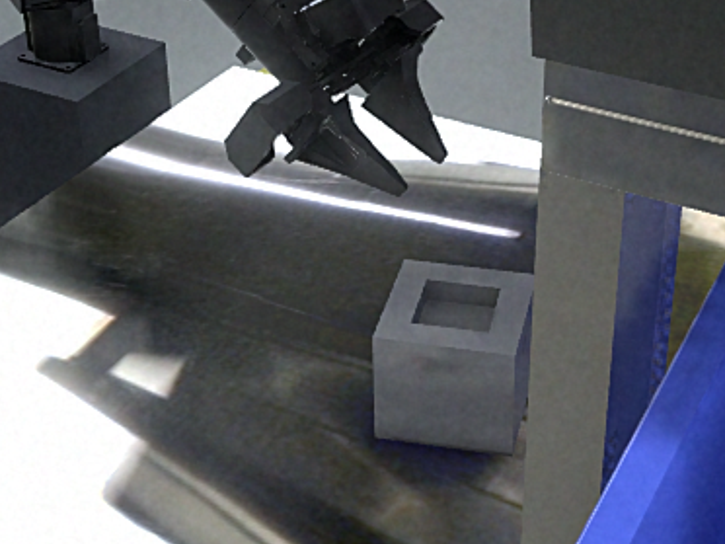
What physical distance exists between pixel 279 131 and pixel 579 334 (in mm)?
414

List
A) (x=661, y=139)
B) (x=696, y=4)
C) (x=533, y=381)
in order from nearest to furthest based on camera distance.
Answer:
(x=696, y=4) < (x=661, y=139) < (x=533, y=381)

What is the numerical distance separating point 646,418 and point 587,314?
0.06 metres

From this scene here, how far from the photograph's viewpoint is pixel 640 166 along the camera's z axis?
1.511ft

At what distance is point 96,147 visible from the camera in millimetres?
1548

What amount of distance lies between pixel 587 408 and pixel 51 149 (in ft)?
3.33

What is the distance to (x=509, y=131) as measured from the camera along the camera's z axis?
297.3 centimetres

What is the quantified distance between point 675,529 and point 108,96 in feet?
3.48

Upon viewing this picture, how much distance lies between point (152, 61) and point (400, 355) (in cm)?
67.0

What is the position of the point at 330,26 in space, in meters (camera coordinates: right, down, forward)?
(-0.020, -0.154, 1.015)

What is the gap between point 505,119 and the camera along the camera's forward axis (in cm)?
301.1

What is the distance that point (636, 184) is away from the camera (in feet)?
1.52

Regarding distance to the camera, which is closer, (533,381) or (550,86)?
(550,86)

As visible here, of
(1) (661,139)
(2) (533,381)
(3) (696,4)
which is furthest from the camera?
(2) (533,381)

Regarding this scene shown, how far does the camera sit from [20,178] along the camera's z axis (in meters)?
1.60

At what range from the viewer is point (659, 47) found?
0.43 m

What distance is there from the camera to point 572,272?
599mm

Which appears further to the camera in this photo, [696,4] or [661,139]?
[661,139]

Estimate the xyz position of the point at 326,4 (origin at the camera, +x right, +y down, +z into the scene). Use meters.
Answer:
(-0.023, -0.167, 1.008)

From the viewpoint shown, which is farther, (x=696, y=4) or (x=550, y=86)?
(x=550, y=86)

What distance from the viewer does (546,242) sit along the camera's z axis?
59.8 cm

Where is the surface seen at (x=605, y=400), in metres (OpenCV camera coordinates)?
(0.093, 0.049, 0.622)

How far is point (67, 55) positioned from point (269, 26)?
1.818 feet
